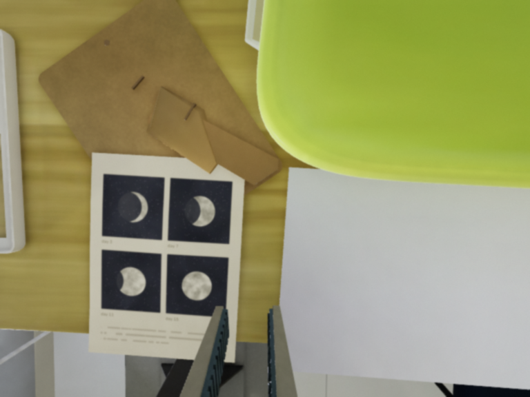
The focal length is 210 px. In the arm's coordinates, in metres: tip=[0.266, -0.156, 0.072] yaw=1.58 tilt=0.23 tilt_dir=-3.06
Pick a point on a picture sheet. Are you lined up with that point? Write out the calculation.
Picture sheet: at (159, 213)
Where the gripper would land: (256, 266)
Error right in the image ~ -0.097 m
Error up in the image ~ 0.056 m
Image right, in the arm's axes = (cos(yaw), sin(yaw)) = (cos(1.58), sin(1.58)) = (-0.009, 1.000)
Image up, in the arm's axes = (-sin(yaw), cos(yaw)) = (-1.000, -0.009)
Move = error right * image right + error up * image up = -0.097 * (-0.009, 1.000) + 0.056 * (-1.000, -0.009) = (-0.055, -0.098) m
Goal = tip + move = (0.266, -0.156) + (-0.055, -0.098) = (0.211, -0.254) m
Length of the move = sqrt((-0.055)**2 + (-0.098)**2) = 0.112 m
Lined up (within 0.02 m)? 0.112 >= 0.02, so no
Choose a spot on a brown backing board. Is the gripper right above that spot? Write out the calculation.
Brown backing board: at (156, 74)
Where the gripper would land: (256, 266)
Error right in the image ~ -0.099 m
Error up in the image ~ 0.194 m
Image right, in the arm's axes = (cos(yaw), sin(yaw)) = (cos(1.58), sin(1.58)) = (-0.009, 1.000)
Image up, in the arm's axes = (-sin(yaw), cos(yaw)) = (-1.000, -0.009)
Move = error right * image right + error up * image up = -0.099 * (-0.009, 1.000) + 0.194 * (-1.000, -0.009) = (-0.193, -0.101) m
Goal = tip + move = (0.266, -0.156) + (-0.193, -0.101) = (0.073, -0.257) m
Length of the move = sqrt((-0.193)**2 + (-0.101)**2) = 0.218 m
Lined up (within 0.02 m)? 0.218 >= 0.02, so no
